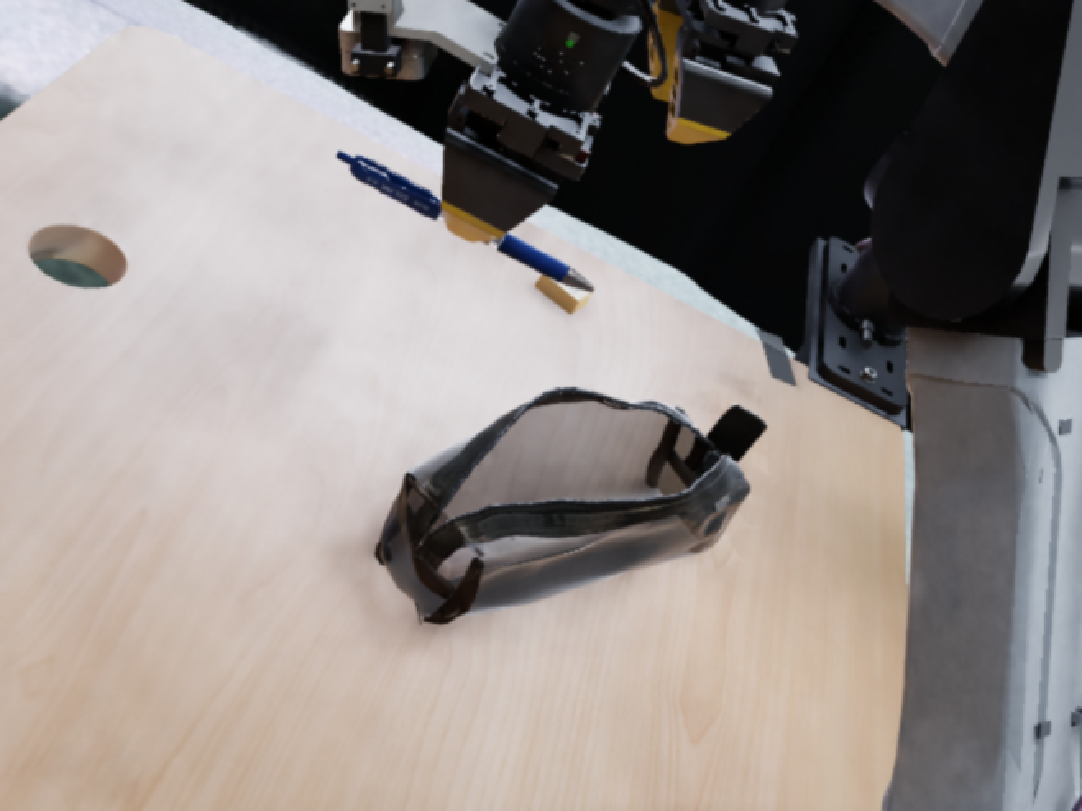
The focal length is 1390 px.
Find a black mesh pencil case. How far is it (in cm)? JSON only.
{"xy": [499, 519], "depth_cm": 63.5}
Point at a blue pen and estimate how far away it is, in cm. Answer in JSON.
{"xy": [406, 189], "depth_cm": 71.1}
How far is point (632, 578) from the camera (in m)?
0.75
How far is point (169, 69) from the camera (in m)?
0.91
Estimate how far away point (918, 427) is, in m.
0.49
